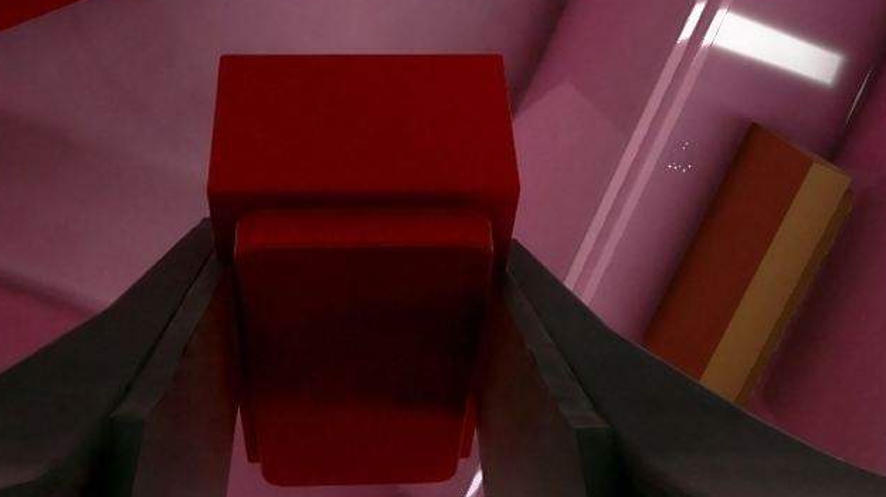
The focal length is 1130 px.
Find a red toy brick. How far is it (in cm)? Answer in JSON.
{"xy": [372, 347], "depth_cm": 12.8}
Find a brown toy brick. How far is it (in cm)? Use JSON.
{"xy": [760, 268], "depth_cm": 23.4}
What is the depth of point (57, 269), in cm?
25.1
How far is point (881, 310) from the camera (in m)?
0.229
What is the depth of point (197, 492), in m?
0.107
